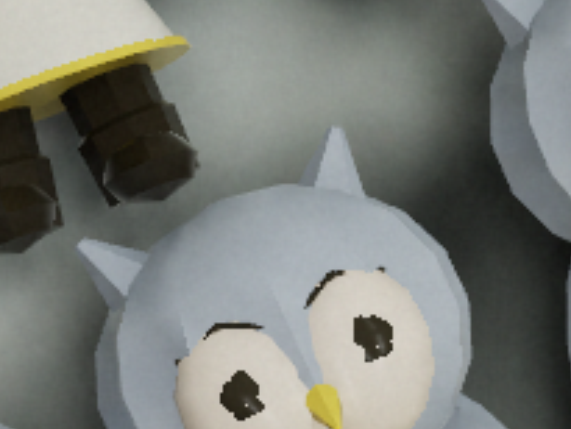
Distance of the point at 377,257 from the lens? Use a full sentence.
Measured from the camera, the point at 377,257 is 0.191 metres away.
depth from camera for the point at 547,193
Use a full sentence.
The estimated depth of the point at 547,193 from the camera is 0.199 metres.
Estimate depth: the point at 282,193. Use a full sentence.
From where the picture was taken, the point at 282,193 is about 0.196 metres away.
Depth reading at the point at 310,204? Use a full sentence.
The z-distance from the camera to the point at 310,204 is 0.193 metres.
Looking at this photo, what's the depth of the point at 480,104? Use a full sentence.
The point at 480,104 sits 0.219 metres from the camera.
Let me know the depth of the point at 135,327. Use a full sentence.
Measured from the camera, the point at 135,327 is 0.191 metres away.
